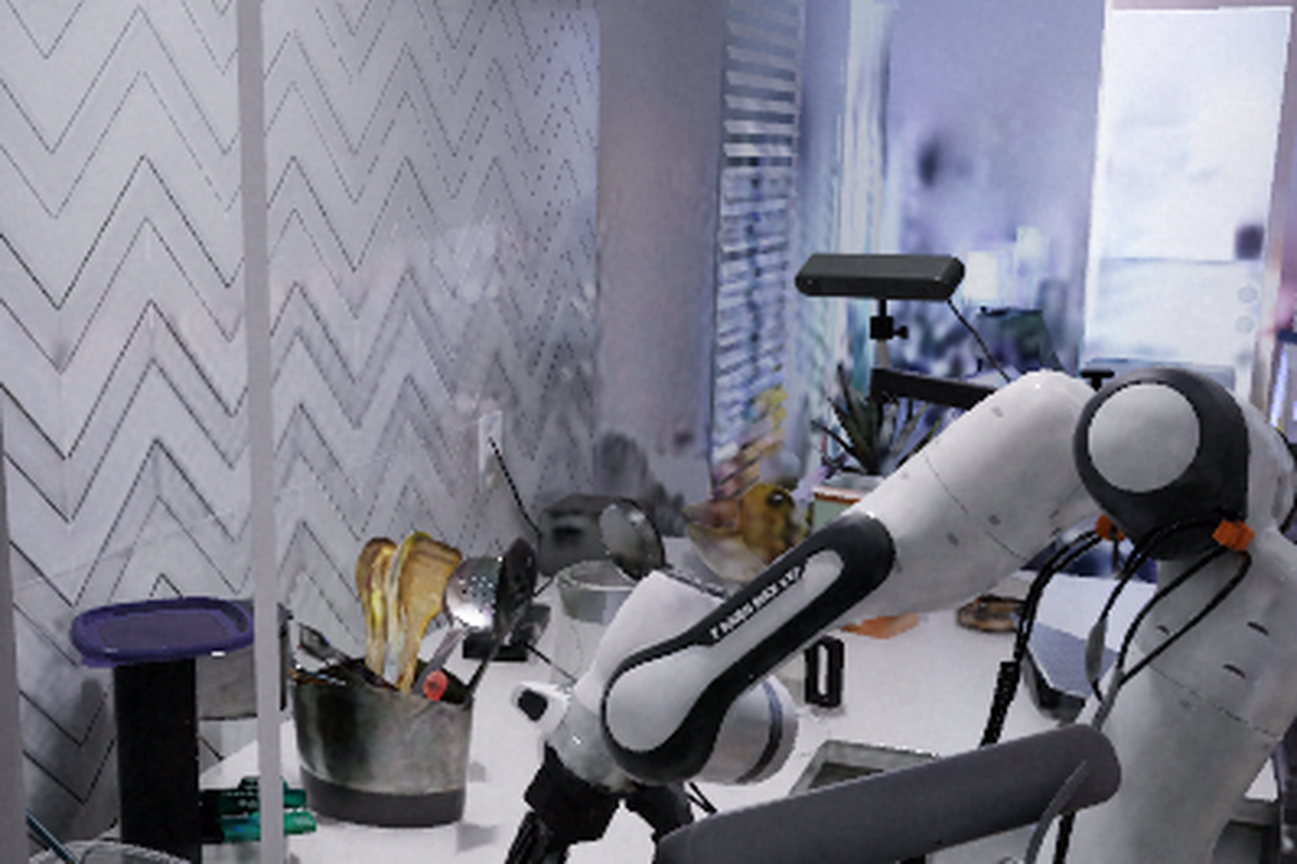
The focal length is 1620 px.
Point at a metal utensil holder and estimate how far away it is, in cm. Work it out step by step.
Location: (415, 764)
Endpoints: (297, 741), (468, 752)
Size in the image = √((468 - 297)² + (752 - 741)²) = 171 px
True size ≈ 18.8 cm
Distance = focal length · true size / size in the image = 1620 · 18.8 / 171 = 178.1 cm
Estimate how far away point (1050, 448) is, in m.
1.099
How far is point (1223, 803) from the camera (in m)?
1.015
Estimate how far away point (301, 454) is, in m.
2.022
